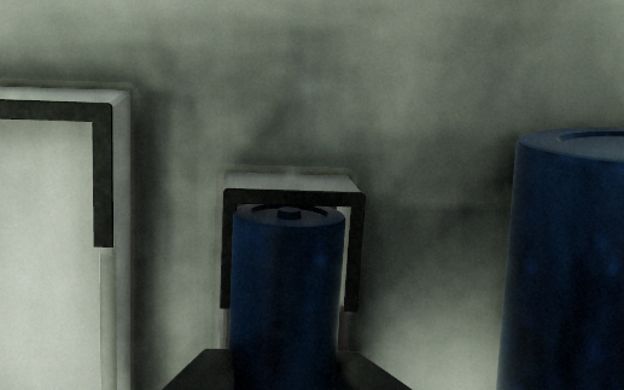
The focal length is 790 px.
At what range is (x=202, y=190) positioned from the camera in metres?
0.116

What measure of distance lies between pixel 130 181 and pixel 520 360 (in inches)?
2.32

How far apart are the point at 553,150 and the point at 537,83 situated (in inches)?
0.90

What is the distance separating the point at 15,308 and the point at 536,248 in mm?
75

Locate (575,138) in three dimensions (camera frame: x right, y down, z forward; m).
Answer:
(0.036, -0.008, 0.113)

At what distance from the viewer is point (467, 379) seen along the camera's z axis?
0.127 metres

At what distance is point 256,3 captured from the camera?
0.364 feet

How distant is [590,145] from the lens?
10.7 centimetres

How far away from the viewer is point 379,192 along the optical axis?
0.389 ft

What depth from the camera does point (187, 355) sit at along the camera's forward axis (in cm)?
12.1

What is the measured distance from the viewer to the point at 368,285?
4.78 inches

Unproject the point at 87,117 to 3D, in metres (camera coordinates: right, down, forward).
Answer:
(-0.026, -0.009, 0.092)

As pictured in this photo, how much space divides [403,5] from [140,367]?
0.066m

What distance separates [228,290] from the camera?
0.105m

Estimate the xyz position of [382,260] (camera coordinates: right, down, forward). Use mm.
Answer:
(10, 10, 121)

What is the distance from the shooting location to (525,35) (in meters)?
0.116
